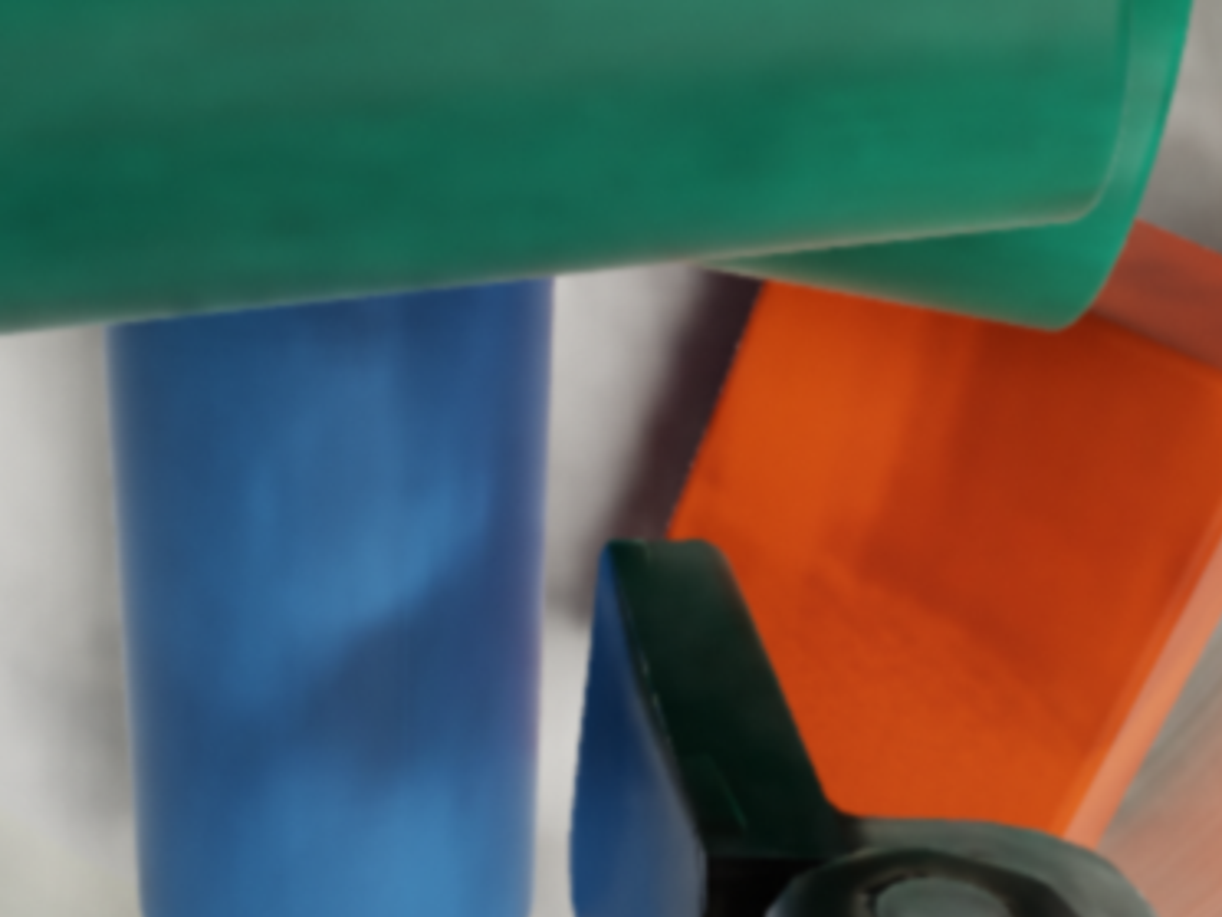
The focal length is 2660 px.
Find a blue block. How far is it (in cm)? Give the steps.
Pixel: (267, 576)
Opposite edges: (124, 670), (541, 643)
Span in the image = √((541 - 124)² + (670 - 643)²) = 418 px
Real span ≈ 2.9 cm
Distance from the camera = focal length · real span / span in the image = 2660 · 2.9 / 418 = 18.5 cm
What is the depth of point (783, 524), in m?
0.178
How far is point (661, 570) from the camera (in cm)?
13.2
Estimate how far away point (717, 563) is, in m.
0.133
